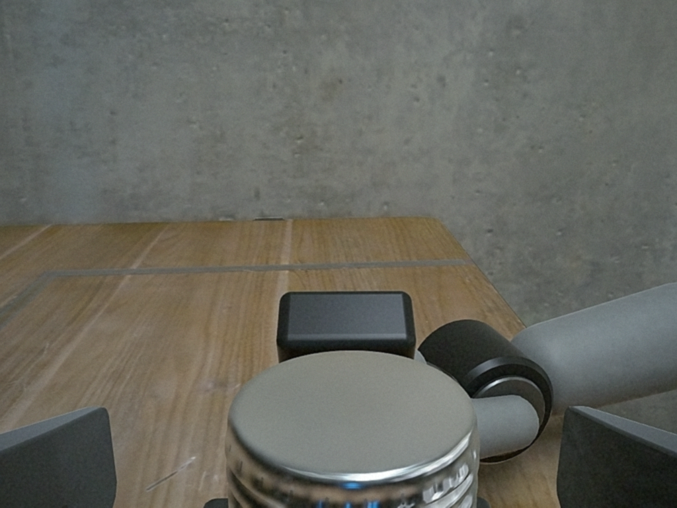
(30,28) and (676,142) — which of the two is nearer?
(30,28)

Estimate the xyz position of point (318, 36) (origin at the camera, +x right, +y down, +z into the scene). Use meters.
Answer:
(-0.027, -0.297, 0.888)

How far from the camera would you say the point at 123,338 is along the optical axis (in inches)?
22.14

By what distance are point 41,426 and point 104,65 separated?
900mm

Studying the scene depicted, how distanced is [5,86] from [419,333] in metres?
0.680

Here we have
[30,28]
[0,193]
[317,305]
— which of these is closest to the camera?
[317,305]

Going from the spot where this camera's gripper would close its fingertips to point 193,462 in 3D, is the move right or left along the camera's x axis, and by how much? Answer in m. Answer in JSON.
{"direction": "left", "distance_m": 0.087}

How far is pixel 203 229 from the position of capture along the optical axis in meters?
0.901

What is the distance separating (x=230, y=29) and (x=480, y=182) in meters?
0.414

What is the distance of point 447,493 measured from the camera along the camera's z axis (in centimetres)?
8.6

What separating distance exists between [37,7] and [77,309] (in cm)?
46.7

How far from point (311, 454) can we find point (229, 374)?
42.5 centimetres

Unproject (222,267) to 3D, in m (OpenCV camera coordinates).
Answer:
(-0.132, 0.015, 0.743)

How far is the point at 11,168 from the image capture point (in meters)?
0.915

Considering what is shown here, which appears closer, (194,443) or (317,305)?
(317,305)

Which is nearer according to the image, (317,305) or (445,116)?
(317,305)

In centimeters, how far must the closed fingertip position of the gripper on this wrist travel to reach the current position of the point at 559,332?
29.6

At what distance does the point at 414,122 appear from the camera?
92.7 cm

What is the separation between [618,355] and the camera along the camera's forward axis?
0.354 meters

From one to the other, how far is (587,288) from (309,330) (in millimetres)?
910

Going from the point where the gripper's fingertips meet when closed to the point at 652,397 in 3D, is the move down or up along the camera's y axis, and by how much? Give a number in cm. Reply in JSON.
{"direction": "down", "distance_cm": 20.9}

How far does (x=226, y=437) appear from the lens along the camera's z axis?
0.096m

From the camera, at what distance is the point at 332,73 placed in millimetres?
903

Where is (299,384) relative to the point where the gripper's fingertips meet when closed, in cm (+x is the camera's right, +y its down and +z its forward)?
(-0.6, -0.7, 1.0)

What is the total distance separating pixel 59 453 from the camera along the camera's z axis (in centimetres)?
7.5

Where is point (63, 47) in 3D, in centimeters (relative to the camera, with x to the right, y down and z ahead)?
(-37.0, -27.7, 87.5)

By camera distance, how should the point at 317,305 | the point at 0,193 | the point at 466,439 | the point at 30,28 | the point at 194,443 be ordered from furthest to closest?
the point at 0,193 > the point at 30,28 > the point at 194,443 > the point at 317,305 > the point at 466,439
